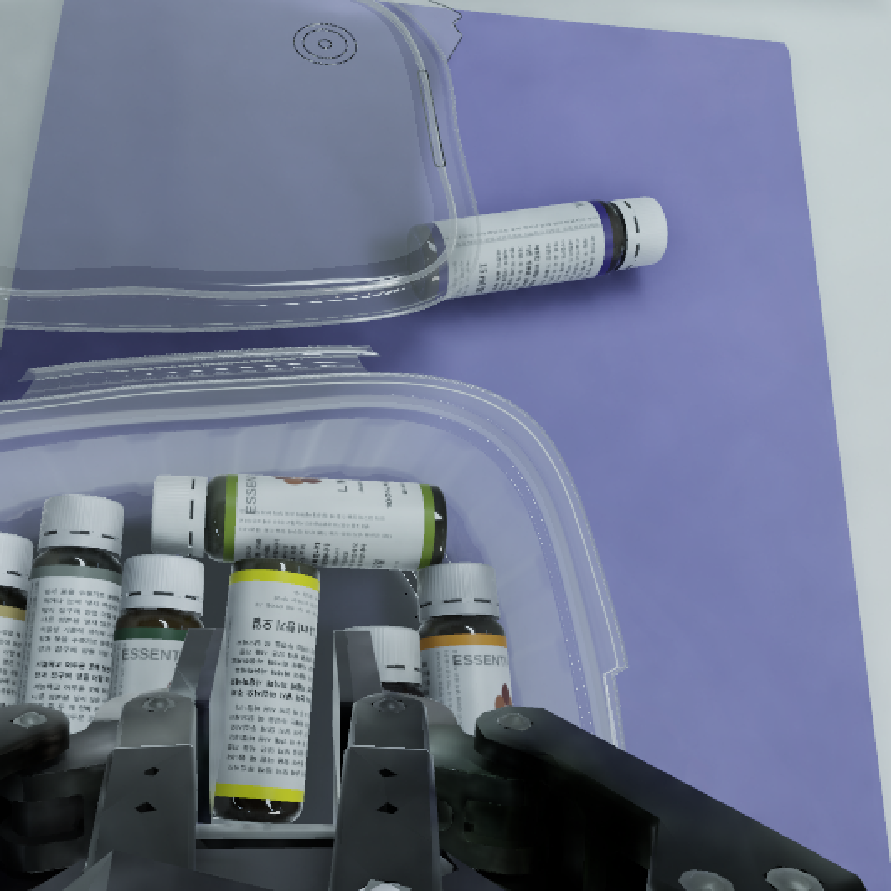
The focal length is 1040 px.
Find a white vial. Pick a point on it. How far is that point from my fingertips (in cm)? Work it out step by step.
Where the fingertips would meet: pixel (279, 679), depth ~ 20.8 cm
White vial: pixel (553, 258), depth ~ 31.3 cm
Ahead = object depth - fingertip depth = 31.3 - 20.8 = 10.5 cm
Right of the fingertips ~ 8.0 cm
Down from the fingertips ~ -9.9 cm
Distance = sqrt(ahead**2 + right**2 + down**2) = sqrt(10.5**2 + 8.0**2 + (-9.9)**2) = 16.5 cm
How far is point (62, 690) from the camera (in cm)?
25.3
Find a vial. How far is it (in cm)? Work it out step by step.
Position in the image: (322, 520)
Edges: (152, 514), (446, 528)
Apparent span = sqrt((446 - 152)**2 + (528 - 514)**2) = 294 px
Actual span ~ 7.7 cm
Depth = focal length * actual span / apparent span = 1040 * 7.7 / 294 = 27.2 cm
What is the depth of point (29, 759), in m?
0.150
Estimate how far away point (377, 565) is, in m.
0.280
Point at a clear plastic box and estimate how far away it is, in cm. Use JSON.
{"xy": [123, 195], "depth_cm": 29.2}
